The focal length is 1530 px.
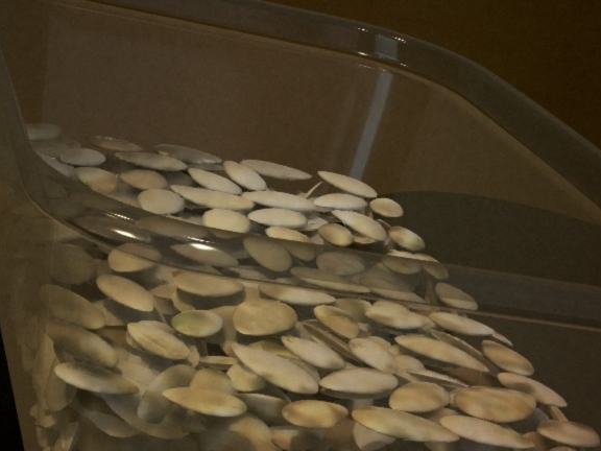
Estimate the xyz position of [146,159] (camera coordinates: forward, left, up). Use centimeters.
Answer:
(37.7, 3.8, 1.6)

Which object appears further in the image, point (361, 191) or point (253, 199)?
point (361, 191)

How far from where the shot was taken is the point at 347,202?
15.23 inches

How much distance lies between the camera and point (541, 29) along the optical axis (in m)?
0.576

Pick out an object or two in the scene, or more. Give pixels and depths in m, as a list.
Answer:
- pumpkin seed (387,207): 0.392 m

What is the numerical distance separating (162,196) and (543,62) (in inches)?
10.32

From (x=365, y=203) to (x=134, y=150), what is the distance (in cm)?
6.1

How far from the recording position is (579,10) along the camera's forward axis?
0.566m

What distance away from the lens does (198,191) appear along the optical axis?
1.195 feet

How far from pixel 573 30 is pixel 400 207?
0.654 ft

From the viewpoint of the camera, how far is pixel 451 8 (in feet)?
1.960

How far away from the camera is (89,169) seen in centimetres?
35.6

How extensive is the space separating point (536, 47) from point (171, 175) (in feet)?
0.783

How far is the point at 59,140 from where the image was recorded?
378 millimetres

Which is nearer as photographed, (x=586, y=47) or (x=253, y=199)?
(x=253, y=199)

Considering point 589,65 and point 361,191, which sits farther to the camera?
point 589,65

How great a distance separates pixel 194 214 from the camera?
36.7 centimetres

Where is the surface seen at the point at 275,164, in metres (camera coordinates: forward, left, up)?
(0.402, 0.006, 0.016)
